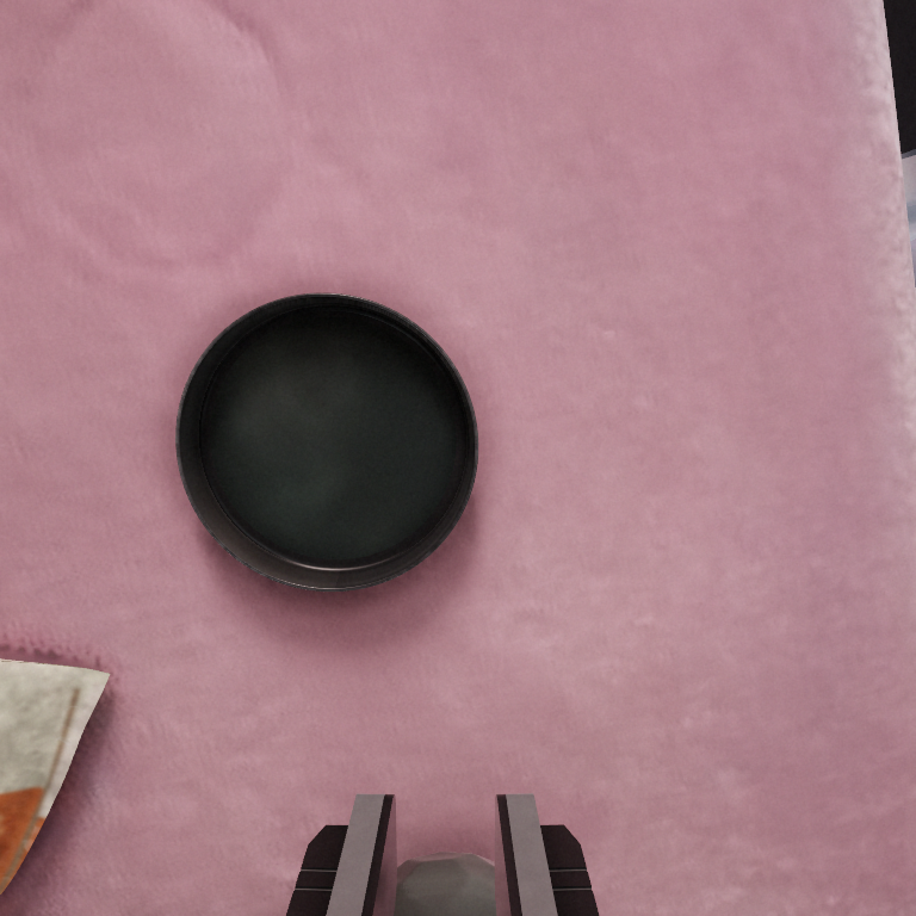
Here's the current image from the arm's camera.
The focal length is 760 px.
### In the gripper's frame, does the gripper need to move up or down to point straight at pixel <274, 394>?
Move up.

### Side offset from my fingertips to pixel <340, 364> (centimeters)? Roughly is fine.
Something like 3cm left.

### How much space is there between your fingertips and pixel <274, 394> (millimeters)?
The gap is 130mm.

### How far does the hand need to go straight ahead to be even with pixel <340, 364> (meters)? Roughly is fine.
Around 0.10m forward.

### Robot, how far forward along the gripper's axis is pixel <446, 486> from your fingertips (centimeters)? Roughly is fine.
It's 10cm.

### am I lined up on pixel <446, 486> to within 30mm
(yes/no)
No.

